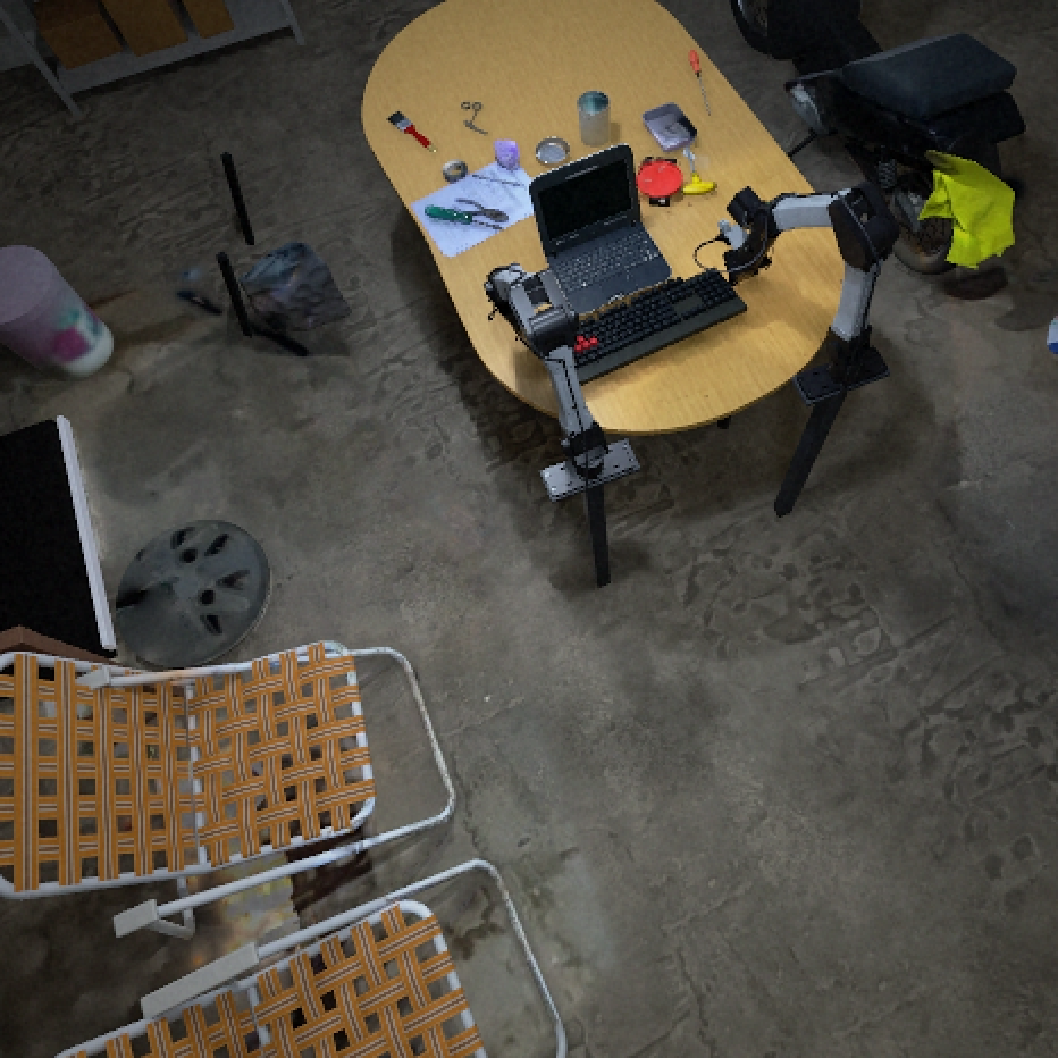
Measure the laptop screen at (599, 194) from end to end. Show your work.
Real size ~ 26.2 cm
Opposite edges: (536, 219), (635, 180)
Size in pixels = sqrt((635 - 536)**2 + (219 - 180)**2) = 106 px
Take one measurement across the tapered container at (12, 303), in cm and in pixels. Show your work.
Real size ~ 29.3 cm
Opposite edges: (13, 349), (62, 277)
Size in pixels = sqrt((62 - 13)**2 + (349 - 277)**2) = 87 px
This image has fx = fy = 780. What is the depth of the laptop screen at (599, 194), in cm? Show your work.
Depth = focal length * real size / size in pixels = 780 * 26.2 / 106 = 192.8 cm
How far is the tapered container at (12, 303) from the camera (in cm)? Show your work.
Depth = focal length * real size / size in pixels = 780 * 29.3 / 87 = 262.7 cm
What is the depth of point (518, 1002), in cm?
203.2
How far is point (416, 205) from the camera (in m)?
2.05
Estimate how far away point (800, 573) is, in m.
2.42
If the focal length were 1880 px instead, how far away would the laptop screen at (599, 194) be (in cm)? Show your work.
Depth = focal length * real size / size in pixels = 1880 * 26.2 / 106 = 464.7 cm
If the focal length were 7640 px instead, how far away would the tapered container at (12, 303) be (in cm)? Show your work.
Depth = focal length * real size / size in pixels = 7640 * 29.3 / 87 = 2573.0 cm
